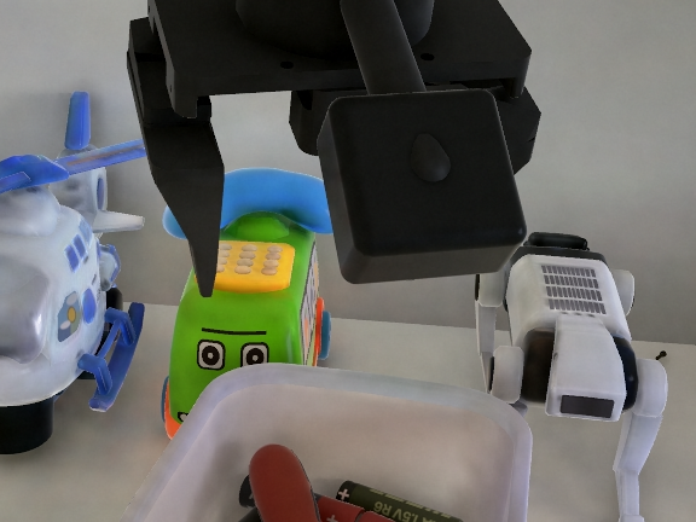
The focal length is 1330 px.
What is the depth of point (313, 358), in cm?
61.5
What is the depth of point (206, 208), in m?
0.390
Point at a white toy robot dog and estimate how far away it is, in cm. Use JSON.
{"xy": [558, 360], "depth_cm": 49.7}
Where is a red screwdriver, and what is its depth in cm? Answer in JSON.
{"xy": [286, 483], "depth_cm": 48.5}
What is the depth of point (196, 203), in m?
0.387
